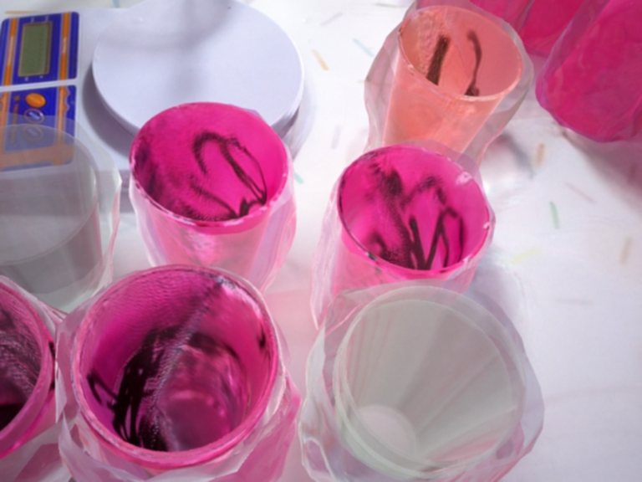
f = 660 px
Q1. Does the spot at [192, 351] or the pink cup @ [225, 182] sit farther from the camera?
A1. The pink cup @ [225, 182]

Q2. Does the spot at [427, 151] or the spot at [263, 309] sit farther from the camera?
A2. The spot at [427, 151]

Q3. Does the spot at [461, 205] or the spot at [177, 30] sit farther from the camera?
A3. The spot at [177, 30]

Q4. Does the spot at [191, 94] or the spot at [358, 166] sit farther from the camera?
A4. The spot at [191, 94]

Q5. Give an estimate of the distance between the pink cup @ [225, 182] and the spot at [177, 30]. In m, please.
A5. 0.153 m

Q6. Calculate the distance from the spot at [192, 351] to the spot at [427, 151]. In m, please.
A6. 0.152 m

